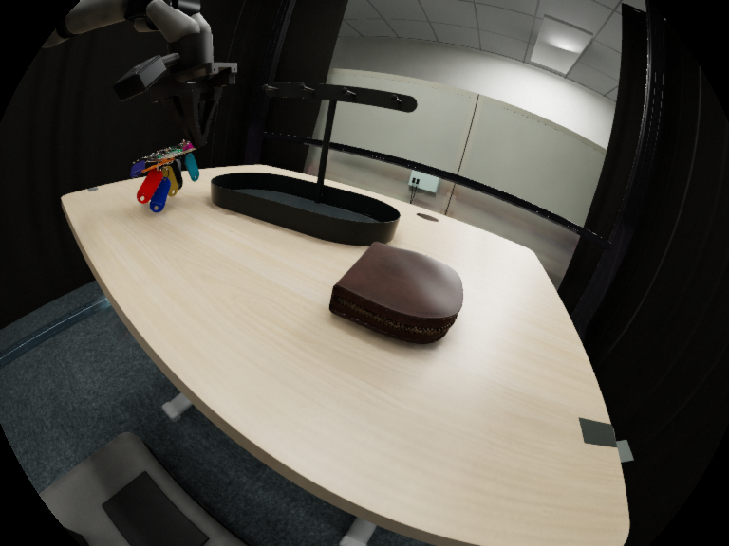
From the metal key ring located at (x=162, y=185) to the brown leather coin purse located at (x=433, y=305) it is 34.7 cm.
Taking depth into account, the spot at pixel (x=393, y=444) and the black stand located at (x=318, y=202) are 39.0 cm apart.
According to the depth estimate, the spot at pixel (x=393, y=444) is 10.5 cm from the camera.
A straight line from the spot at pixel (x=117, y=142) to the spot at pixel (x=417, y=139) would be 174.5 cm long.
